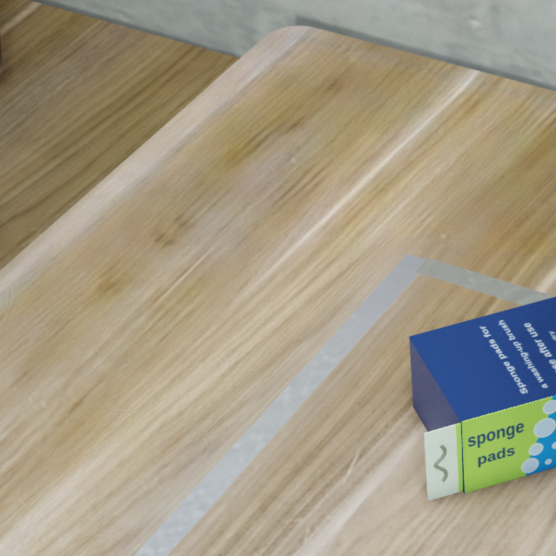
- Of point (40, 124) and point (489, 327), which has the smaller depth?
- It's point (489, 327).
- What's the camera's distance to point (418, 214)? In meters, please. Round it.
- Somewhere near 1.6 m.
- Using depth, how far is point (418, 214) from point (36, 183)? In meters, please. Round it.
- Around 0.3 m, point to point.
